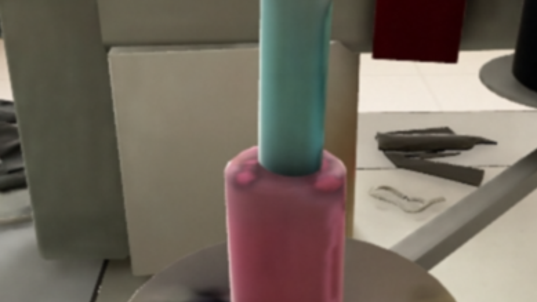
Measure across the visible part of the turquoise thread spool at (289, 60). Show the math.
Physical size: about 1.9 cm
Endpoints: (259, 60), (328, 61)
Size in pixels = sqrt((328 - 259)^2 + (61 - 60)^2) = 69 px
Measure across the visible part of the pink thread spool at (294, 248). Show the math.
Physical size: about 3.6 cm
Endpoints: (227, 248), (343, 248)
Size in pixels = 343 - 227 = 116 px
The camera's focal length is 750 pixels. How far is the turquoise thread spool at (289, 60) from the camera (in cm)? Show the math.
Distance from the camera = focal length * physical size / size in pixels = 750 * 1.9 / 69 = 20.7 cm
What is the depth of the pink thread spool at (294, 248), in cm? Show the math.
Distance from the camera = focal length * physical size / size in pixels = 750 * 3.6 / 116 = 23.3 cm
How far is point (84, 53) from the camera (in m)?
0.415
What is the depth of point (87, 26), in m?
0.410
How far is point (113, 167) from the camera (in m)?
0.440
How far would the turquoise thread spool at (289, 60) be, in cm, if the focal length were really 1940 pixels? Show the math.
Distance from the camera = focal length * physical size / size in pixels = 1940 * 1.9 / 69 = 53.4 cm
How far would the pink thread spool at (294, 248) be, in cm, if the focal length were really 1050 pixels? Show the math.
Distance from the camera = focal length * physical size / size in pixels = 1050 * 3.6 / 116 = 32.6 cm
